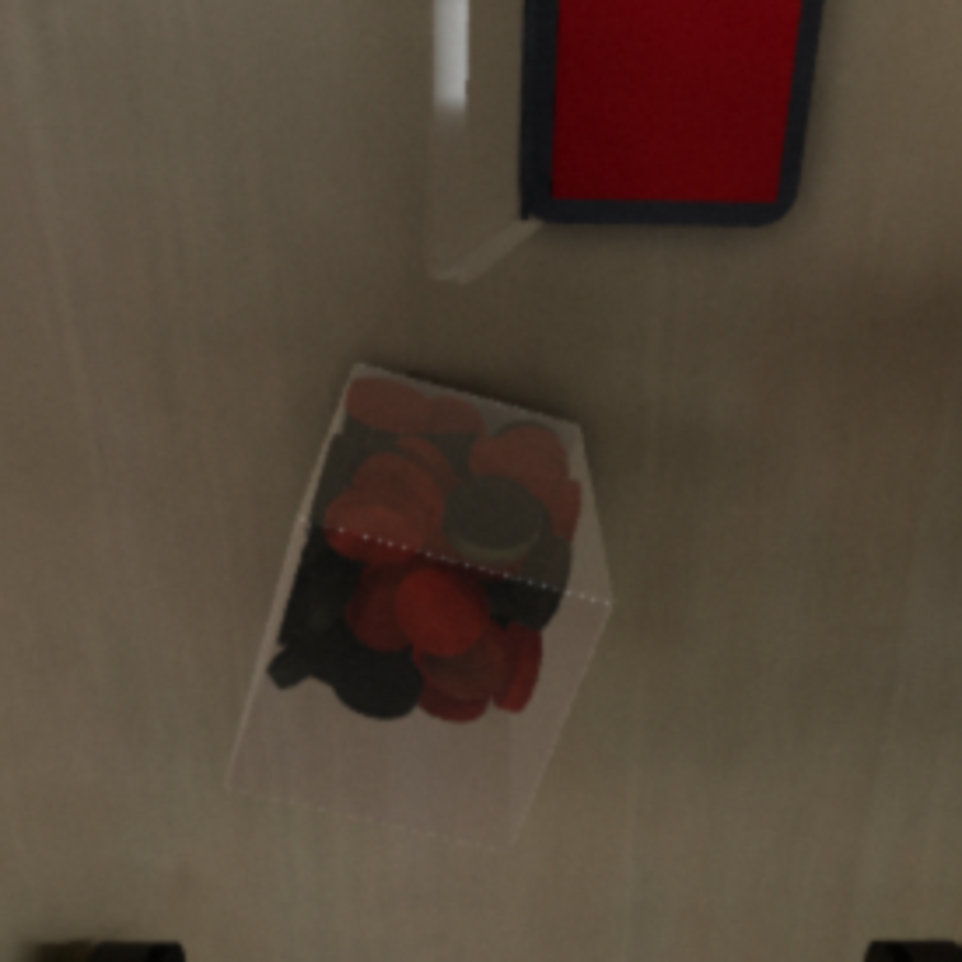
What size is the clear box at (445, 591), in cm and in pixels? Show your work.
Actual size ≈ 13.0 cm
Edges: (382, 825), (497, 402)
Size in the image = √((497 - 382)² + (825 - 402)²) = 438 px
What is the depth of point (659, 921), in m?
0.429
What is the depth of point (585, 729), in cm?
38.9
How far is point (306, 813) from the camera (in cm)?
40.3
